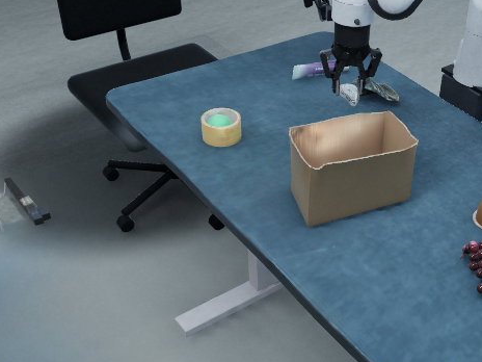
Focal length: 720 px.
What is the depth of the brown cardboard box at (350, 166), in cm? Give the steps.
Physical span ≈ 26.2 cm
Edge pixels: (290, 179), (415, 152)
Span in the image = √((415 - 290)² + (179 - 152)²) = 128 px
Distance = focal length · physical span / span in the image = 720 · 26.2 / 128 = 147.4 cm
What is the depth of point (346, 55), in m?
1.524
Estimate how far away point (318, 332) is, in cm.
221.3
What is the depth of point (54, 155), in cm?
288.0
